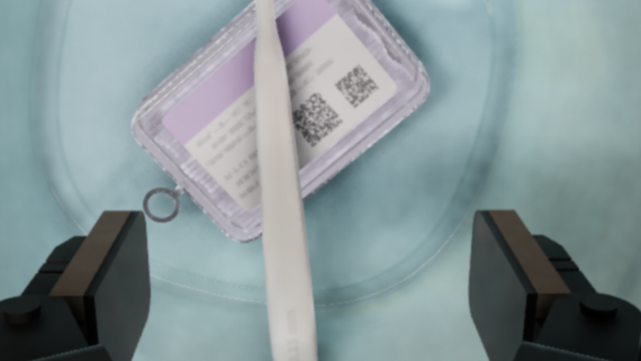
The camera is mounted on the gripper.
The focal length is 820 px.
Question: How far is the spot at pixel (43,245) away from the toothbrush at (297,352)? Use a full sentence.
Answer: A string stretched from the spot at pixel (43,245) to the toothbrush at (297,352) would measure 9.5 centimetres.

Question: camera to the toothbrush at (297,352) distance pls
Use a full sentence.
Answer: The camera sees the toothbrush at (297,352) at a depth of 27.2 centimetres.

Question: What is the range offset of the spot at pixel (43,245) behind the spot at pixel (603,324)? Use a full sentence.
Answer: From the viewpoint, the spot at pixel (43,245) is farther than the spot at pixel (603,324) by approximately 17.5 centimetres.

Question: Please report the distance between the lens and the spot at pixel (73,154). Use a full sentence.
Answer: The camera is separated from the spot at pixel (73,154) by 29.0 centimetres.

Question: Depth of the spot at pixel (470,66) from the viewer? Use a full sentence.
Answer: Relative to the camera, the spot at pixel (470,66) sits at a depth of 28.5 centimetres.

